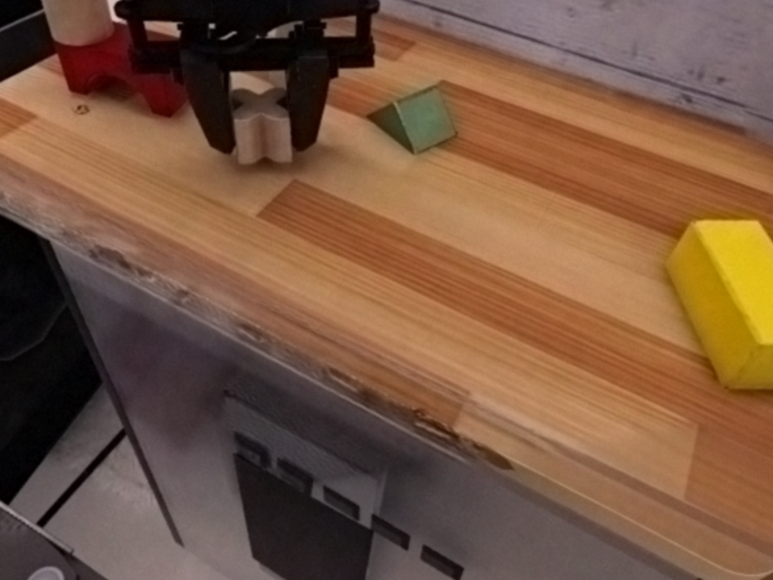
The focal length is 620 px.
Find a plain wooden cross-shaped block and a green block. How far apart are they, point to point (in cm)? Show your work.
Plain wooden cross-shaped block: at (254, 126), depth: about 27.5 cm
Green block: at (427, 109), depth: about 31.7 cm
Offset in the image plane: about 8.2 cm
Depth offset = 31.7 - 27.5 = 4.2 cm
Straight-line distance = sqrt(offset in the image plane^2 + depth offset^2) = sqrt(8.2^2 + 4.2^2) = 9.2 cm
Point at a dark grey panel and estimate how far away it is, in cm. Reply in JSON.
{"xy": [329, 493], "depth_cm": 31.9}
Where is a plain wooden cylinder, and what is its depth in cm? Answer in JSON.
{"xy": [92, 25], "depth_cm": 30.0}
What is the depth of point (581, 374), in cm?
22.9
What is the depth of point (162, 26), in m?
0.39
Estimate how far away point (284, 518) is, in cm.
38.4
